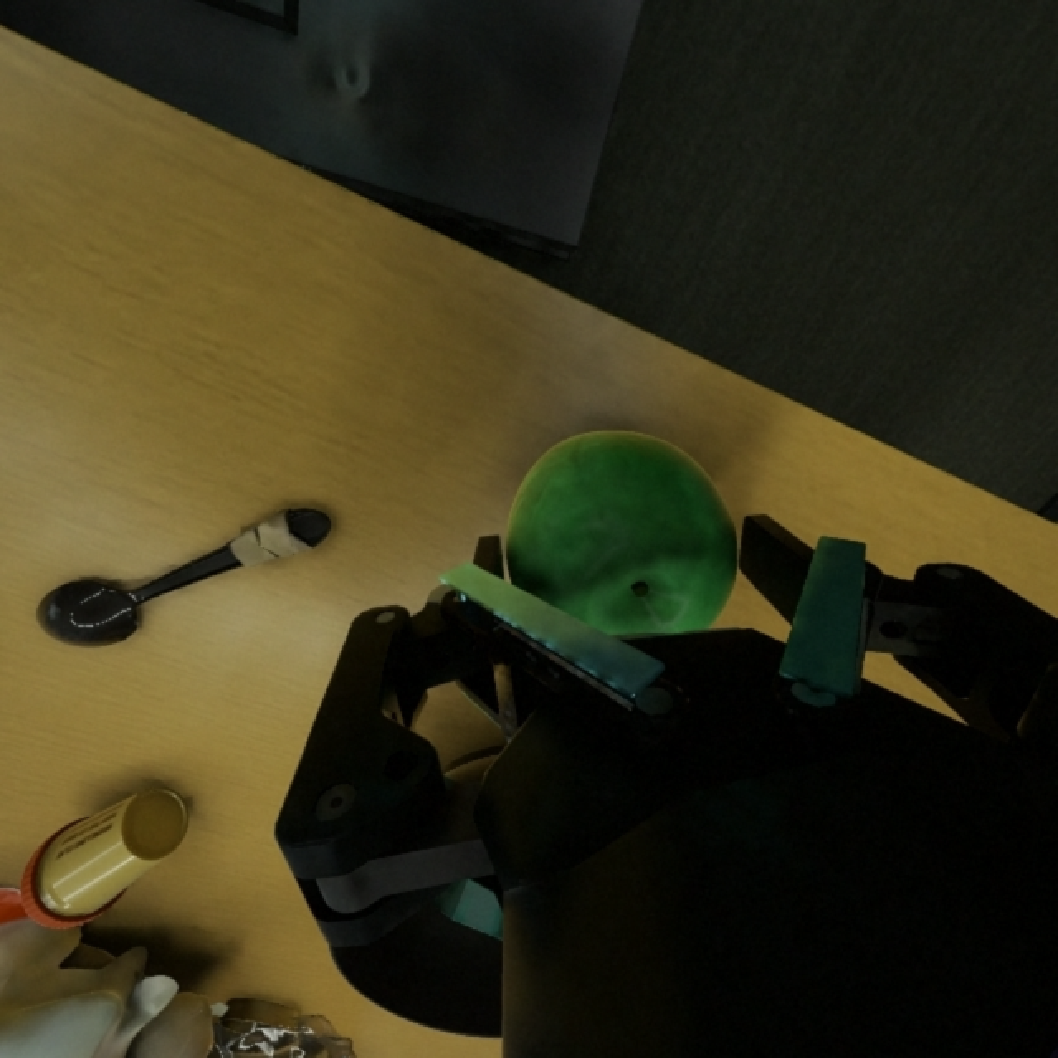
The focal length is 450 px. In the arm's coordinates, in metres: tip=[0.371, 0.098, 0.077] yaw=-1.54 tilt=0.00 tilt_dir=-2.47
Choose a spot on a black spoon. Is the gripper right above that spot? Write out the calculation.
Black spoon: at (108, 624)
Where the gripper would land: (602, 512)
Error right in the image ≈ -0.226 m
Error up in the image ≈ -0.032 m
Image right, in the arm's axes = (cos(yaw), sin(yaw)) = (cos(-1.54), sin(-1.54)) = (0.031, -1.000)
Image up, in the arm's axes = (-sin(yaw), cos(yaw)) = (1.000, 0.031)
Move = error right × image right + error up × image up = -0.226 × (0.031, -1.000) + (-0.032) × (1.000, 0.031) = (-0.039, 0.225) m
Target = tip + move = (0.371, 0.098) + (-0.039, 0.225) = (0.332, 0.323) m
Distance to move = √((-0.039)² + 0.225²) = 0.228 m
Lined up (within 0.02 m)? 0.228 ≥ 0.02, so no
